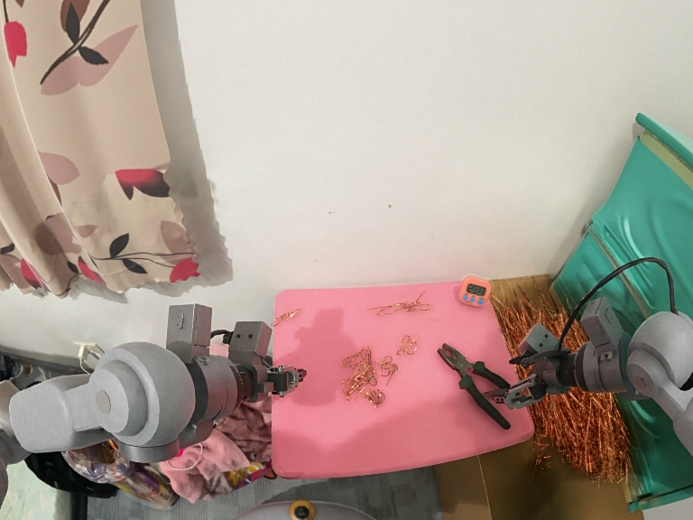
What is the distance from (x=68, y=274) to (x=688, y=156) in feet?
3.785

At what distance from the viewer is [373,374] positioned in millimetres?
544

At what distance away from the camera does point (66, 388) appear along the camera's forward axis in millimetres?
198

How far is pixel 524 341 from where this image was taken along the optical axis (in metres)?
0.385

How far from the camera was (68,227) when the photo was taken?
433mm

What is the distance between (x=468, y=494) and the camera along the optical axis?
670 millimetres

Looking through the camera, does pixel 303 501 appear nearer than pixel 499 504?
No

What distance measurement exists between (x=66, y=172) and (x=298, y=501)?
2.870 feet

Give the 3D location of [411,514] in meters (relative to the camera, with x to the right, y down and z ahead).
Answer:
(0.217, 0.856, 0.834)

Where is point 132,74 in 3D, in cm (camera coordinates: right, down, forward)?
(-26.2, -22.6, 28.6)

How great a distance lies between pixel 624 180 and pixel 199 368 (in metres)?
0.739

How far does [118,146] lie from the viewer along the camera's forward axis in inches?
13.71

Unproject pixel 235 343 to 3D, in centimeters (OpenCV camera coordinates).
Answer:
(-14.4, 10.8, 39.0)

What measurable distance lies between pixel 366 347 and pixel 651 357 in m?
0.468

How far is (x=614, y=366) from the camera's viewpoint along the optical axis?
0.268 metres

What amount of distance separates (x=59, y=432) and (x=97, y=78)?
402mm

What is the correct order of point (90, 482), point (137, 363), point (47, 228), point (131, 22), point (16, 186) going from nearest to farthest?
1. point (137, 363)
2. point (131, 22)
3. point (16, 186)
4. point (47, 228)
5. point (90, 482)

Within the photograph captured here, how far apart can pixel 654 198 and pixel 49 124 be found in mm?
952

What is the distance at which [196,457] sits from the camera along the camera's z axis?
64.3 cm

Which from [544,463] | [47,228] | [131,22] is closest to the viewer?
[131,22]

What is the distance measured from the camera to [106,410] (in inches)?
7.05

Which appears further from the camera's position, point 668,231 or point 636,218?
point 636,218

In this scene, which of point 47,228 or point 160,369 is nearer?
point 160,369
